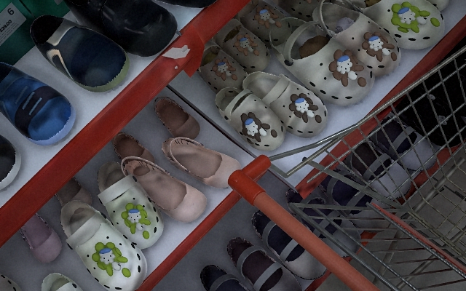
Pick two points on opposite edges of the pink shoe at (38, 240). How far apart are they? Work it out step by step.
Physical size ≈ 5.3 cm
Opposite edges: (30, 248), (53, 229)
Apparent size = √((53 − 30)² + (248 − 229)²) = 30 px
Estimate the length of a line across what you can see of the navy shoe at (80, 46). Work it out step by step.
Physical size ≈ 7.4 cm
Opposite edges: (61, 72), (93, 30)
Apparent size = √((93 − 61)² + (72 − 30)²) = 53 px
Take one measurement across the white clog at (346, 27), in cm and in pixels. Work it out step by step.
Physical size ≈ 17.1 cm
Opposite edges: (316, 6), (398, 64)
Apparent size = √((398 − 316)² + (64 − 6)²) = 100 px
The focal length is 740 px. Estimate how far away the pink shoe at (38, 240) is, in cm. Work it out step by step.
Distance = focal length × physical size / apparent size = 740 × 5.3 / 30 = 130.7 cm
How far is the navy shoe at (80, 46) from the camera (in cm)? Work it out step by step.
Distance = focal length × physical size / apparent size = 740 × 7.4 / 53 = 103.3 cm
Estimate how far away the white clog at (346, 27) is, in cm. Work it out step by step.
Distance = focal length × physical size / apparent size = 740 × 17.1 / 100 = 126.5 cm
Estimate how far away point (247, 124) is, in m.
1.255
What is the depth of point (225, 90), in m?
1.327
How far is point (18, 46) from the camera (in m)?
1.042
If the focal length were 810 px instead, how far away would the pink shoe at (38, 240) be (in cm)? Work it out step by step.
Distance = focal length × physical size / apparent size = 810 × 5.3 / 30 = 143.1 cm
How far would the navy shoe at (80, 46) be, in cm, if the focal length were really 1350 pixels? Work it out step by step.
Distance = focal length × physical size / apparent size = 1350 × 7.4 / 53 = 188.5 cm
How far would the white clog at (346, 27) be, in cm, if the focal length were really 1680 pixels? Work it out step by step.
Distance = focal length × physical size / apparent size = 1680 × 17.1 / 100 = 287.3 cm
